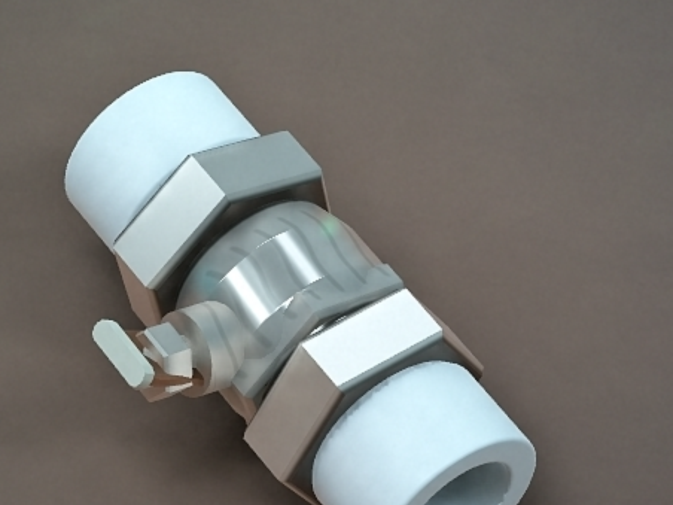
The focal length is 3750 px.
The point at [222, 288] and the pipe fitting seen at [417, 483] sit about 53 mm from each other.
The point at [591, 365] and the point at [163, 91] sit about 94 mm from each other.
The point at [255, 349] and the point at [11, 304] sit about 64 mm from each other.
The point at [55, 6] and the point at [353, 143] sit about 68 mm from each other.
